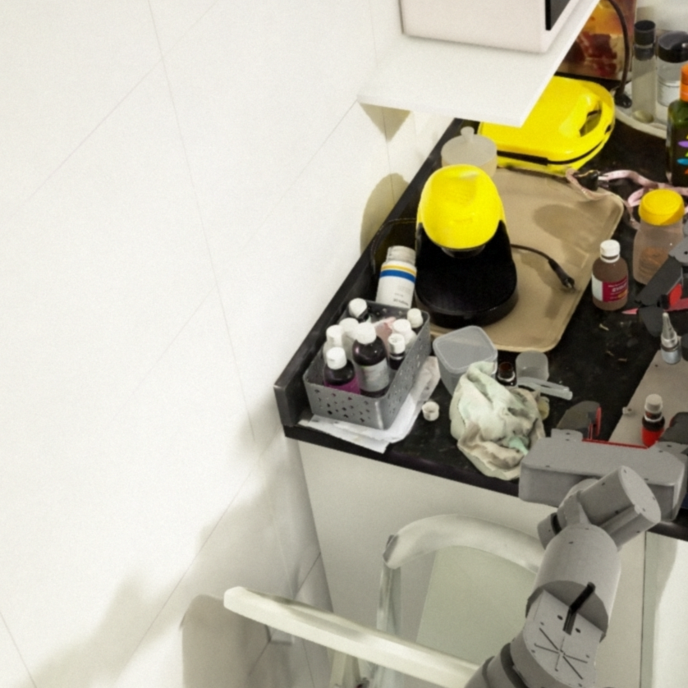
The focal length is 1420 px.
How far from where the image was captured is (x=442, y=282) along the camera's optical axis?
2.287m

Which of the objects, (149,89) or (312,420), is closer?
(149,89)

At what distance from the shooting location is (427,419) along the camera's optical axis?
6.931 ft

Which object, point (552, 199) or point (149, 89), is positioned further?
point (552, 199)

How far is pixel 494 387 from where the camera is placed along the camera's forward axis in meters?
2.033

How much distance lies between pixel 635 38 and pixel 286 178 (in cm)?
84.6

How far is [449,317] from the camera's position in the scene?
7.318 feet

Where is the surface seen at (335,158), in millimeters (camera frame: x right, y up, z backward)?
(-13, 278, -2123)

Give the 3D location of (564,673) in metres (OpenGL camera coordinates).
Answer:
(0.178, -0.266, -1.145)

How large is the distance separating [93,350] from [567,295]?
91.6 centimetres

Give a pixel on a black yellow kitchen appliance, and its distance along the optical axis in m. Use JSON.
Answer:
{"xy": [471, 279], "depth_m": 2.283}

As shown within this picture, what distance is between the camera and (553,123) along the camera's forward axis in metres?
2.491

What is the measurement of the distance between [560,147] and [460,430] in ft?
2.097

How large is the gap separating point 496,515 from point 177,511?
50.0 cm

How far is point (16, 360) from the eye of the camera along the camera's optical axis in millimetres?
1501

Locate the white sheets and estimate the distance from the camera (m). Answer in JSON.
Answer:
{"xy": [370, 443], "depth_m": 2.090}

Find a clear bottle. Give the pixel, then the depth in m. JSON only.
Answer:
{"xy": [643, 80], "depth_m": 2.555}

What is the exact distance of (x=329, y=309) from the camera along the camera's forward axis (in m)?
2.202

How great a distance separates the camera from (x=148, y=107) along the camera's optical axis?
5.355 ft
